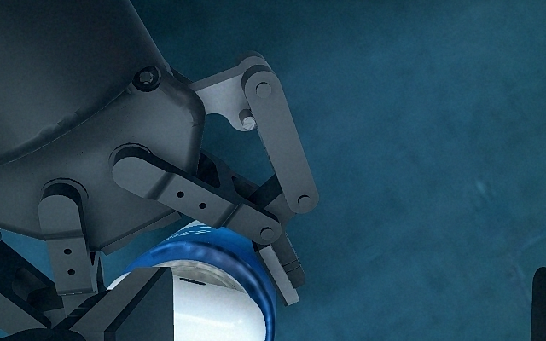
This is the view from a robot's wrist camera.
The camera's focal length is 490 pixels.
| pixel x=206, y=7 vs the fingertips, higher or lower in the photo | higher |
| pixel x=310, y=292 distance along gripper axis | 0.17 m |
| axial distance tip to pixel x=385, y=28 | 0.18 m |
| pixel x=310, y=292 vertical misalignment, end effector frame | down by 0.05 m |
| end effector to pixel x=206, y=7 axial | 0.18 m |
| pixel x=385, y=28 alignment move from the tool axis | right by 0.05 m and up by 0.10 m |
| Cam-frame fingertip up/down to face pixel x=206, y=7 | up |
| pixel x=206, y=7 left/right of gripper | left |
